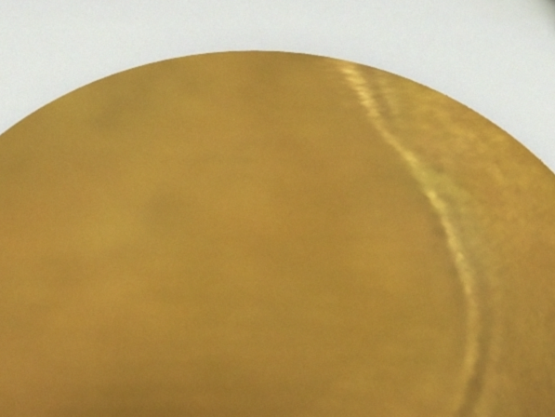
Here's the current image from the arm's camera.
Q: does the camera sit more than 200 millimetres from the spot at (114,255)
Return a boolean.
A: False
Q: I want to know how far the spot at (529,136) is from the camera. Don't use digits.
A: One hundred eighty-five millimetres
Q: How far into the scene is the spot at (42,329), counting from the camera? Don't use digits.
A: One hundred twenty-nine millimetres
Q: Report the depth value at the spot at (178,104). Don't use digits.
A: One hundred fifty-three millimetres
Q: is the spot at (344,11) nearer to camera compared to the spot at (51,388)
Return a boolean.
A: False
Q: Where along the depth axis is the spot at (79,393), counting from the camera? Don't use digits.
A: One hundred twenty-four millimetres
